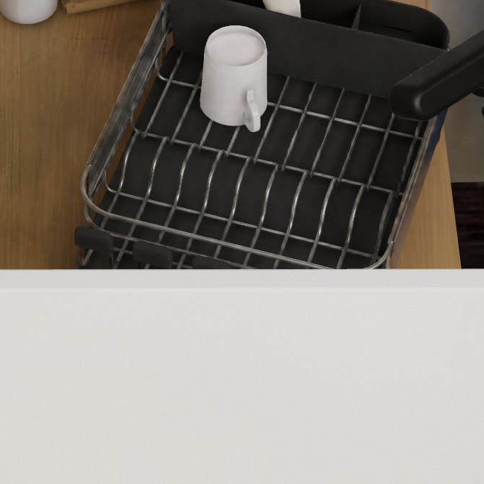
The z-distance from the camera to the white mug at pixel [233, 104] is 8 feet.
